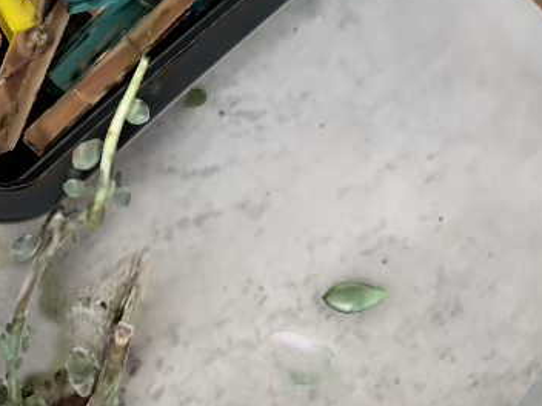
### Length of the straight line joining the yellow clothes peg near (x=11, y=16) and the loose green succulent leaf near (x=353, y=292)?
16 cm

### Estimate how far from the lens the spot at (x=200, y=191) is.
46 cm

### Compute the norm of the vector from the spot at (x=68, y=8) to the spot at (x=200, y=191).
8 cm

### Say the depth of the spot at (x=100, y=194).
38 cm

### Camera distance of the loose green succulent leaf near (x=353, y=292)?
46 cm

